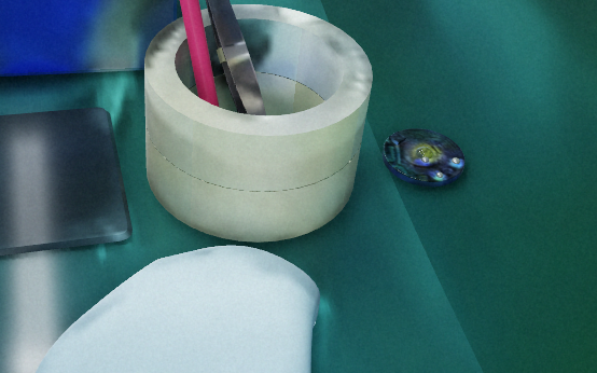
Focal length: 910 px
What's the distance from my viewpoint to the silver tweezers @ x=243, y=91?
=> approximately 40.6 cm
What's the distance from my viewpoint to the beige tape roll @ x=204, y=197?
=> approximately 38.4 cm
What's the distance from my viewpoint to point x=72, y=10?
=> approximately 44.8 cm
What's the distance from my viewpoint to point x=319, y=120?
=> approximately 36.8 cm
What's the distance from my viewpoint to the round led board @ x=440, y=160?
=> approximately 44.5 cm
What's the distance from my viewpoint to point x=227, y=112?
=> approximately 36.5 cm
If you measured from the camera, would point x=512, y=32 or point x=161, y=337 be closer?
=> point x=161, y=337
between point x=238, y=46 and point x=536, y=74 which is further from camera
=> point x=536, y=74
